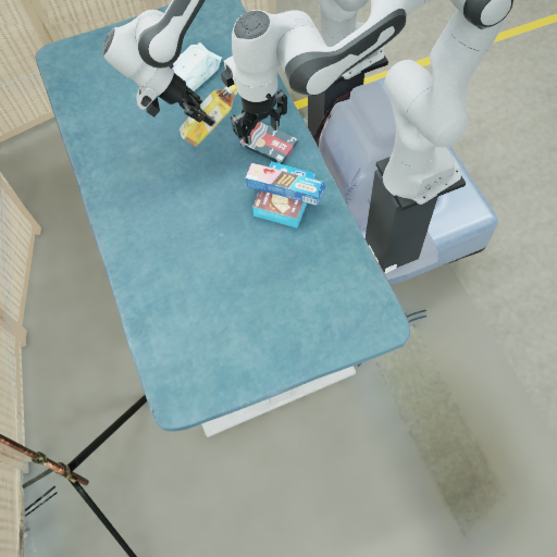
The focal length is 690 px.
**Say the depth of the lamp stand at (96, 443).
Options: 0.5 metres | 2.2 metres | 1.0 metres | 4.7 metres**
2.2 metres

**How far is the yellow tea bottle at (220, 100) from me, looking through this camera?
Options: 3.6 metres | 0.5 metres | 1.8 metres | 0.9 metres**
1.8 metres

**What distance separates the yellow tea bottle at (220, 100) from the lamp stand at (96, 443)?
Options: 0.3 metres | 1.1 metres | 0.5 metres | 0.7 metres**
1.1 metres

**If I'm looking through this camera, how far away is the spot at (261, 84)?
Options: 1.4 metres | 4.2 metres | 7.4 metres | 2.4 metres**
1.4 metres

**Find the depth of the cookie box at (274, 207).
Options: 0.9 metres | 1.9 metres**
1.9 metres

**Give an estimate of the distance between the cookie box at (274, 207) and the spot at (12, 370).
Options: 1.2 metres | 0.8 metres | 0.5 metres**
1.2 metres

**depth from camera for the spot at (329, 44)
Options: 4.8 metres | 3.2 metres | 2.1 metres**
2.1 metres

